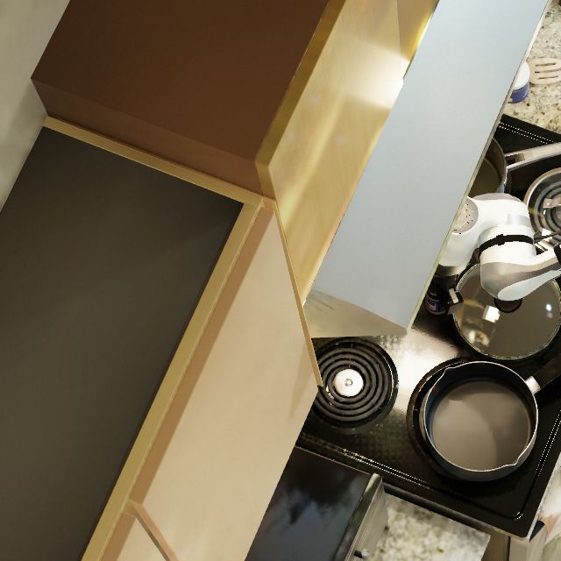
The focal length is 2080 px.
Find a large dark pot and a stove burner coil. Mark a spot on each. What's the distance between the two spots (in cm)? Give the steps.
Large dark pot: at (493, 417), depth ≈ 382.6 cm
Stove burner coil: at (345, 387), depth ≈ 387.4 cm
Offset across the image ≈ 27.5 cm
Depth offset = 387.4 − 382.6 = 4.8 cm
Straight-line distance = √(offset across the image² + depth offset²) = √(27.5² + 4.8²) = 27.9 cm
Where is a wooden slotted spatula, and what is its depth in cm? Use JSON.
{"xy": [535, 78], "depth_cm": 410.7}
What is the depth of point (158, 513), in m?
2.568
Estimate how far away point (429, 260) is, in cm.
311.4
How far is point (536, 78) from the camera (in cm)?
410.7
